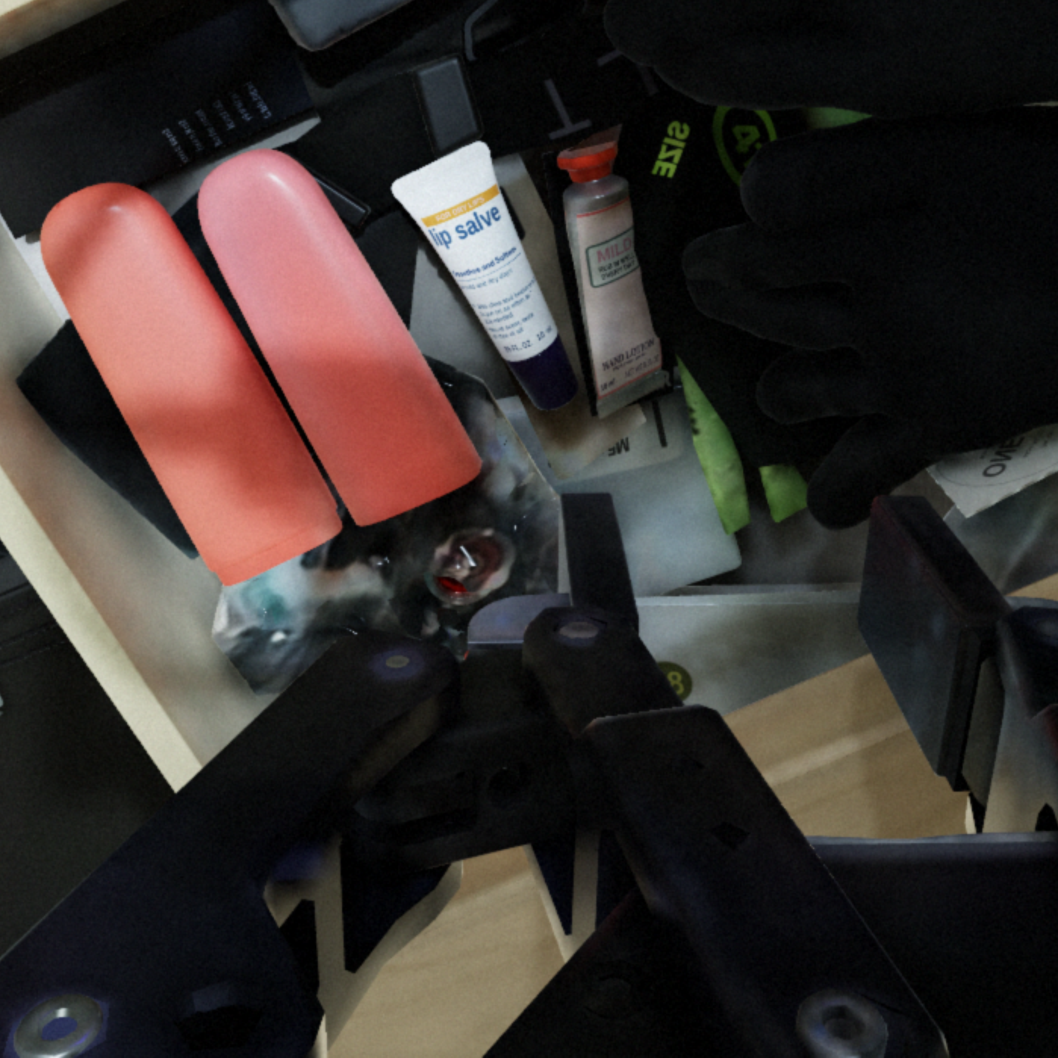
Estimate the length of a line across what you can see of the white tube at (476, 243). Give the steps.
Real size ≈ 6.2 cm
Endpoints: (435, 161), (533, 355)
Size in pixels = √((533 − 435)² + (355 − 161)²) = 217 px
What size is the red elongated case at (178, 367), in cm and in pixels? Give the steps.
Real size ≈ 11.8 cm
Endpoints: (80, 190), (286, 561)
Size in pixels = √((286 − 80)² + (561 − 190)²) = 424 px
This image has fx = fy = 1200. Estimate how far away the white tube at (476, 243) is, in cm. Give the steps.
Depth = focal length × real size ÷ size in pixels = 1200 × 6.2 ÷ 217 = 34.3 cm
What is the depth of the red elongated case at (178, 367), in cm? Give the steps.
Depth = focal length × real size ÷ size in pixels = 1200 × 11.8 ÷ 424 = 33.4 cm
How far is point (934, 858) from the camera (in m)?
0.096
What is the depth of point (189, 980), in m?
0.078
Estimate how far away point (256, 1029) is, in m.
0.075
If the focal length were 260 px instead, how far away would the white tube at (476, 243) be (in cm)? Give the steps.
Depth = focal length × real size ÷ size in pixels = 260 × 6.2 ÷ 217 = 7.4 cm
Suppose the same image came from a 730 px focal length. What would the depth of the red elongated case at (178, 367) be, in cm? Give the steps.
Depth = focal length × real size ÷ size in pixels = 730 × 11.8 ÷ 424 = 20.3 cm
